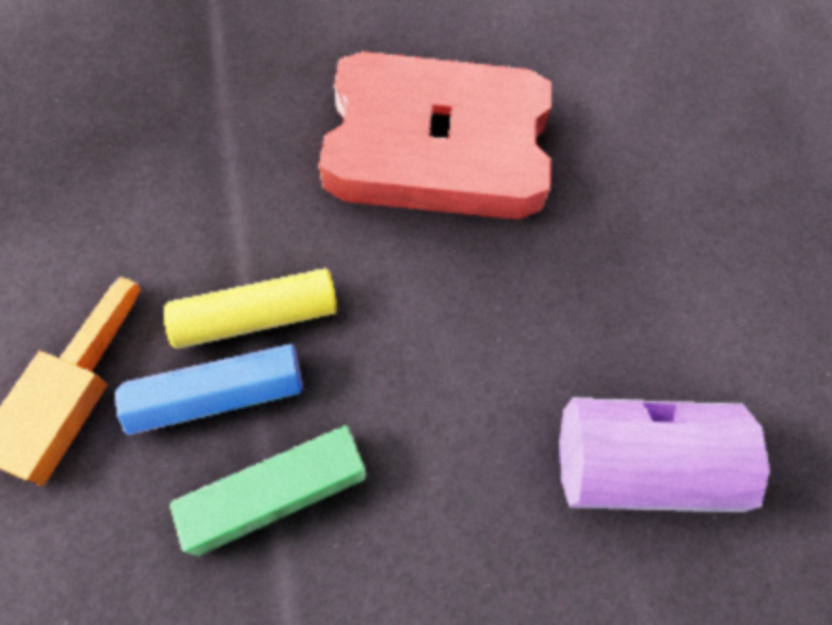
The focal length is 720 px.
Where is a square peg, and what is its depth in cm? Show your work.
Location: (268, 488)
Opposite edges: (177, 532), (357, 452)
Size in pixels = √((357 - 177)² + (532 - 452)²) = 197 px
Physical size ≈ 5.4 cm
Distance from the camera = focal length · physical size / size in pixels = 720 · 5.4 / 197 = 19.7 cm
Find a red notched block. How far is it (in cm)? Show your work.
Location: (456, 176)
Opposite edges: (341, 125), (536, 145)
Size in pixels = √((536 - 341)² + (145 - 125)²) = 196 px
Physical size ≈ 7.3 cm
Distance from the camera = focal length · physical size / size in pixels = 720 · 7.3 / 196 = 26.8 cm
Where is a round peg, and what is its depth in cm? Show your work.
Location: (194, 330)
Opposite edges: (165, 326), (332, 291)
Size in pixels = √((332 - 165)² + (326 - 291)²) = 171 px
Physical size ≈ 5.3 cm
Distance from the camera = focal length · physical size / size in pixels = 720 · 5.3 / 171 = 22.3 cm
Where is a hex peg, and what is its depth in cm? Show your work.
Location: (160, 409)
Opposite edges: (117, 410), (299, 366)
Size in pixels = √((299 - 117)² + (410 - 366)²) = 187 px
Physical size ≈ 5.4 cm
Distance from the camera = focal length · physical size / size in pixels = 720 · 5.4 / 187 = 20.8 cm
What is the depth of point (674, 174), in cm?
28.9
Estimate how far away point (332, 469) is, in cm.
21.2
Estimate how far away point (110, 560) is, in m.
0.210
